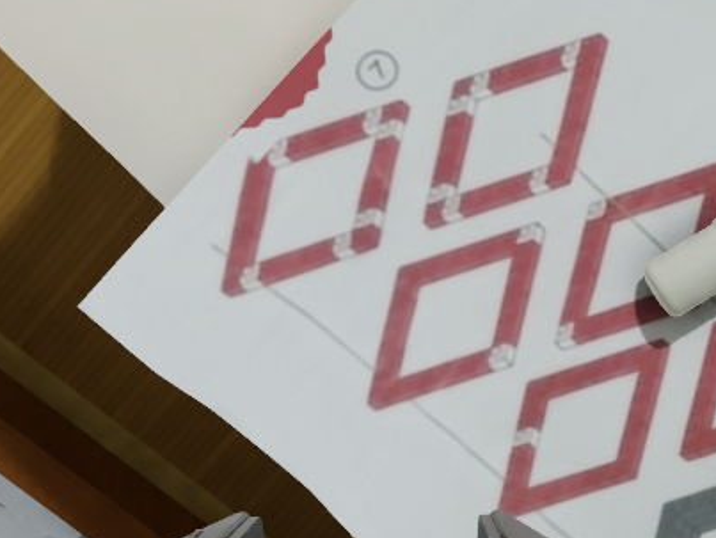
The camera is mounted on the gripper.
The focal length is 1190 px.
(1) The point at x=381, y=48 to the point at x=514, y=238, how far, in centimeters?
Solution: about 5.6 centimeters
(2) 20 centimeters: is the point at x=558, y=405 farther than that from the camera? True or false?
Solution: true
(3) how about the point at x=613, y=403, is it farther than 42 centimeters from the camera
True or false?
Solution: false
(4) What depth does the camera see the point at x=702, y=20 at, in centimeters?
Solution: about 28.0 centimeters
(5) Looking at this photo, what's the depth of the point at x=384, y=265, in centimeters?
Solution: about 29.2 centimeters
